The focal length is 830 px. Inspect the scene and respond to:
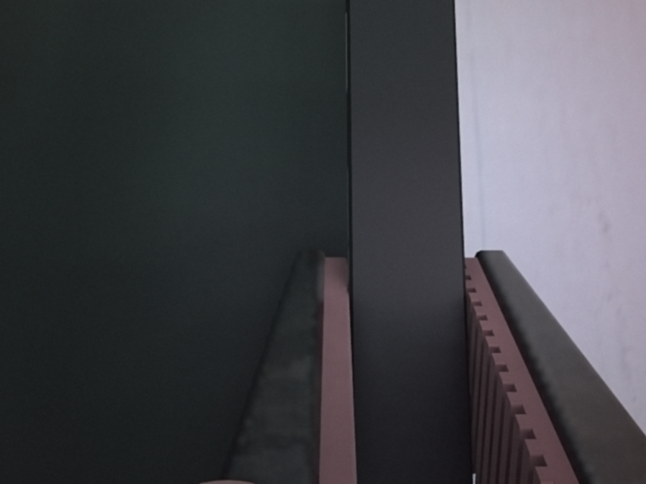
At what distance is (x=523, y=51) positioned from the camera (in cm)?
38.0

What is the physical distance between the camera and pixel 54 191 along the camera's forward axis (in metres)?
0.14

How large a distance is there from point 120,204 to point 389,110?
0.182 ft

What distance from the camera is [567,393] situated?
78mm

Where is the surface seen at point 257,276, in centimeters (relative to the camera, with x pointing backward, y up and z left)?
(-13.9, -0.6, 1.1)

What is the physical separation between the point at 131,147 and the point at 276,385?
0.08 metres

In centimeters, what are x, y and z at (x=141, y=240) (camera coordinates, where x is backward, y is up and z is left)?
(-14.0, 0.0, 3.0)

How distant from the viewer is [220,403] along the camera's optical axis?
0.14m

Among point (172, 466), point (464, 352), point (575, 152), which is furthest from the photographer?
point (575, 152)

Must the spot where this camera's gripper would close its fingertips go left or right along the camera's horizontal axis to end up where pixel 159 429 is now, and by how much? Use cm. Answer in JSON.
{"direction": "left", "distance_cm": 3.7}

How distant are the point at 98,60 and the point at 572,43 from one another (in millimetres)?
288

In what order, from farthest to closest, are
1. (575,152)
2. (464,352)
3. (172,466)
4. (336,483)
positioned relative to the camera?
(575,152), (172,466), (464,352), (336,483)

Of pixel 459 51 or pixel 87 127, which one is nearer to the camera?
pixel 87 127

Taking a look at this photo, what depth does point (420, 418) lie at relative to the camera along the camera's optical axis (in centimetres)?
10.0

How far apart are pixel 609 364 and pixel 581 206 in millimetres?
69

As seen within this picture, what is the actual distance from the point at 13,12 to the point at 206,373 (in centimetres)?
7.3

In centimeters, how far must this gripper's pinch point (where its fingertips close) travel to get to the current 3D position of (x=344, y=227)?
3.0

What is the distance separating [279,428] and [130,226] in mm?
76

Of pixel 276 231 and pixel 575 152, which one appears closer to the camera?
pixel 276 231

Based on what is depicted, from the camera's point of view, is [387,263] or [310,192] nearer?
[387,263]

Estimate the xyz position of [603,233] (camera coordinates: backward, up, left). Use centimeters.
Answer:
(-36.4, 0.4, -12.3)

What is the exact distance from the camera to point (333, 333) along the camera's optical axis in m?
0.09

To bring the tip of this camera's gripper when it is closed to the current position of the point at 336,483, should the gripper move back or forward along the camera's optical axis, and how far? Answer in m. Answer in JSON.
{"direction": "back", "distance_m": 0.050}

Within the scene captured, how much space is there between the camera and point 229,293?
0.455 ft

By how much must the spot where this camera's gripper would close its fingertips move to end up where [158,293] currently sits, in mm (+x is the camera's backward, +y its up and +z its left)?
(-22, 3, 38)

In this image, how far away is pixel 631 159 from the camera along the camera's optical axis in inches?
14.62

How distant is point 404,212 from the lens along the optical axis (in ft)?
0.34
